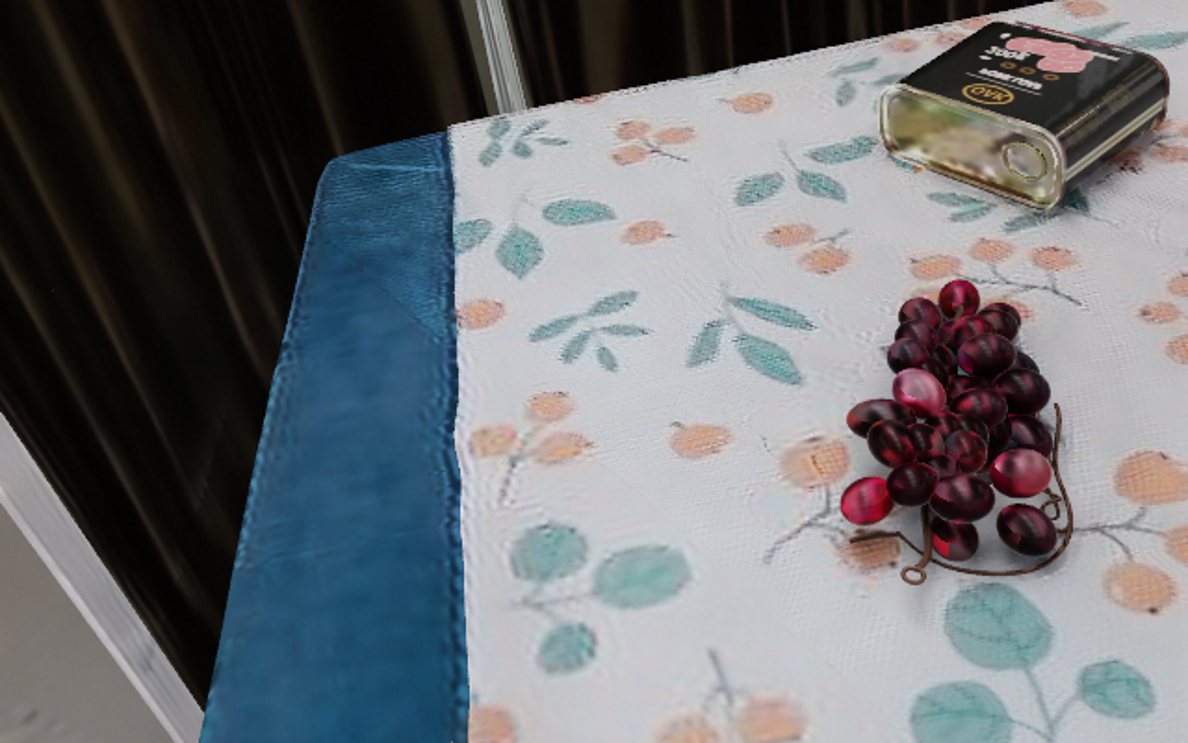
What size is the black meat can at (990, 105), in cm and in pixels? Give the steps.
Actual size ≈ 11.5 cm
Opposite edges: (896, 82), (1133, 141)
Size in the image = √((1133 − 896)² + (141 − 82)²) = 244 px
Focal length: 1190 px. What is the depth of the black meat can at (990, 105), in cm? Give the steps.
Depth = focal length × actual size / size in the image = 1190 × 11.5 / 244 = 56.1 cm
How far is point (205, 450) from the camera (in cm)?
101.5
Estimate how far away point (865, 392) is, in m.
0.484
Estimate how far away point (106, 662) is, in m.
1.358
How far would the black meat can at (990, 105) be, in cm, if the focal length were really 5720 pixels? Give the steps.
Depth = focal length × actual size / size in the image = 5720 × 11.5 / 244 = 269.6 cm
